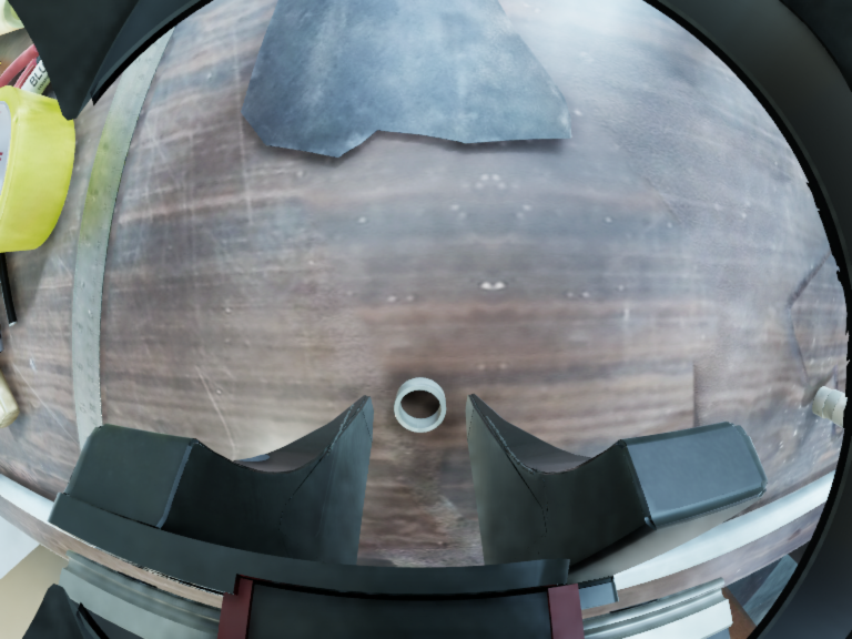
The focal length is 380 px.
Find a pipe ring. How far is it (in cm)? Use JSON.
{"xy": [415, 424], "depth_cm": 15.3}
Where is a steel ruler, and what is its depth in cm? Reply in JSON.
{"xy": [89, 306], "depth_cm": 15.0}
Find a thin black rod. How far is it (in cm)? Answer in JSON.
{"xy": [4, 286], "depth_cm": 14.4}
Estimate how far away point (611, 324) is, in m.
0.15
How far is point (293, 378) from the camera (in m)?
0.16
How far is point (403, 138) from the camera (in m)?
0.14
